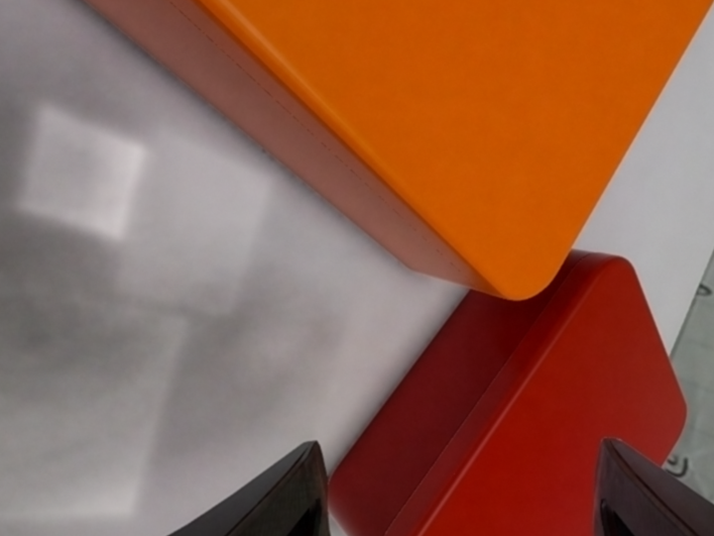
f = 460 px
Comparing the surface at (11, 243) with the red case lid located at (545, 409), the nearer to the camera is the surface at (11, 243).
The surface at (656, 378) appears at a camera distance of 232 millimeters.
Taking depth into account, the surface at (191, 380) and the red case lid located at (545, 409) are 146 millimeters apart.
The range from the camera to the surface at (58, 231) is 158 millimeters.
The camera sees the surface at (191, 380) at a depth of 180 millimeters.
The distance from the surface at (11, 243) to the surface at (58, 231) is 12 millimeters.
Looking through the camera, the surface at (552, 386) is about 185 millimeters away.
